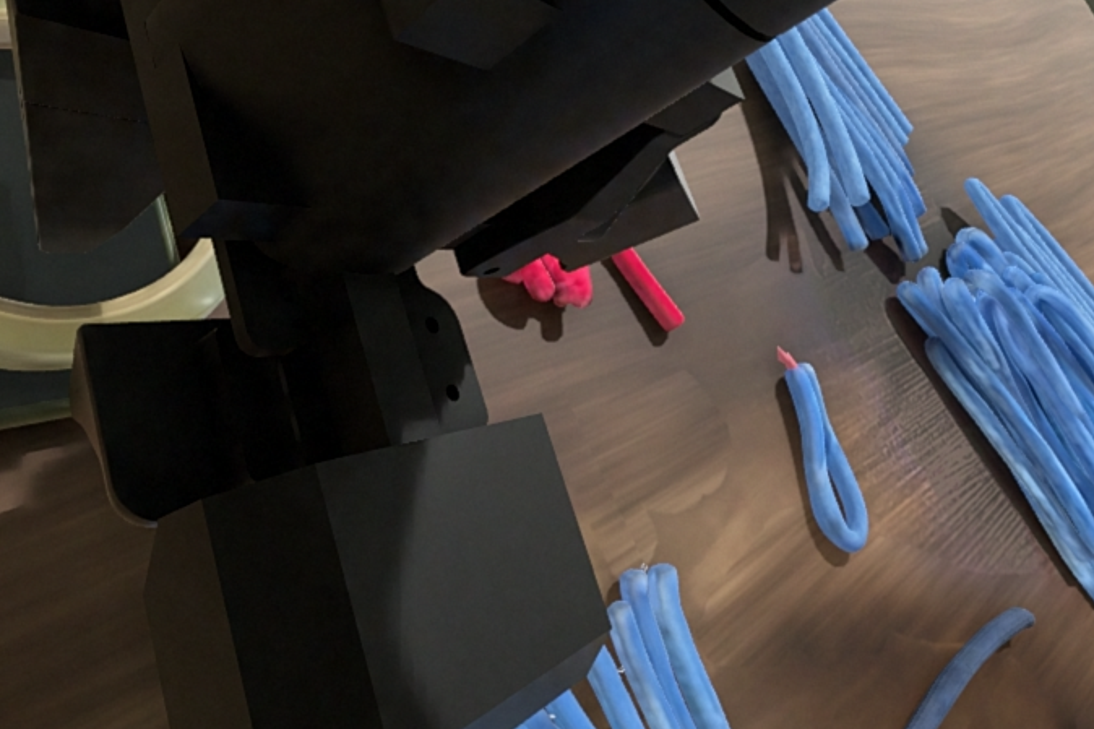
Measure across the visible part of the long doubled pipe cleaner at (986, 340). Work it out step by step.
True size ≈ 8.8 cm
Endpoints: (950, 277), (1043, 441)
Size in the image = √((1043 − 950)² + (441 − 277)²) = 189 px
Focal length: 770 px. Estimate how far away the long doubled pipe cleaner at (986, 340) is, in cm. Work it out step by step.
Distance = focal length × true size / size in the image = 770 × 8.8 / 189 = 35.9 cm
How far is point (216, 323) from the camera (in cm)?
12.1
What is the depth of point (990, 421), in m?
0.361
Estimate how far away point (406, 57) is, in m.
0.078
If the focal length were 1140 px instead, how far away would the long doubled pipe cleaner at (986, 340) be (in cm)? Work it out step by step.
Distance = focal length × true size / size in the image = 1140 × 8.8 / 189 = 53.1 cm
